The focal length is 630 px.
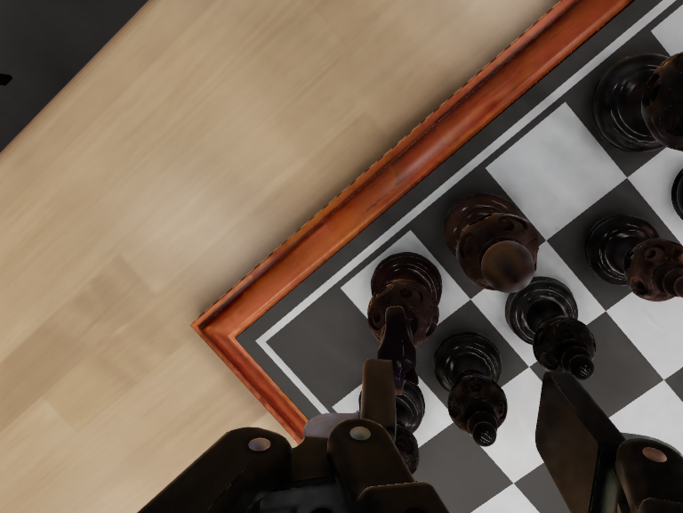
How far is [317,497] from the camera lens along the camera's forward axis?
0.369 ft

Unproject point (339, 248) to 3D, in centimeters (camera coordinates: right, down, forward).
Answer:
(-0.1, -0.3, 27.2)

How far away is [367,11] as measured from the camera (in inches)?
10.58

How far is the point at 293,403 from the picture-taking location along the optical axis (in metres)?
0.29

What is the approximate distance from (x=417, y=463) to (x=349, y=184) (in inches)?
4.82

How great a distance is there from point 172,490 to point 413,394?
0.18m

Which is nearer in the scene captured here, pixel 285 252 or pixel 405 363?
pixel 405 363

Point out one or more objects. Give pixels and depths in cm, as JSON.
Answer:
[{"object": "black pawn", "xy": [558, 343], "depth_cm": 21.6}, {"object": "dark pawn", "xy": [476, 380], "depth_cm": 23.1}]

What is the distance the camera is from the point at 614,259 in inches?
9.60

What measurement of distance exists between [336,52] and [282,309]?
11.4 cm

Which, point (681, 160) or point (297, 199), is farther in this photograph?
point (297, 199)

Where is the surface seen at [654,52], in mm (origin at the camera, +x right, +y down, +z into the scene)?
(120, -78, 242)

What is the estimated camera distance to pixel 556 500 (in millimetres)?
283

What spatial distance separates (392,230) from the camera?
0.27 meters

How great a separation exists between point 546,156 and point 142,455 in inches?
9.57

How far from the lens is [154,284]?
11.99 inches

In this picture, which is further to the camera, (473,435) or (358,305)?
(358,305)

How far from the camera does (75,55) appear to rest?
1282mm
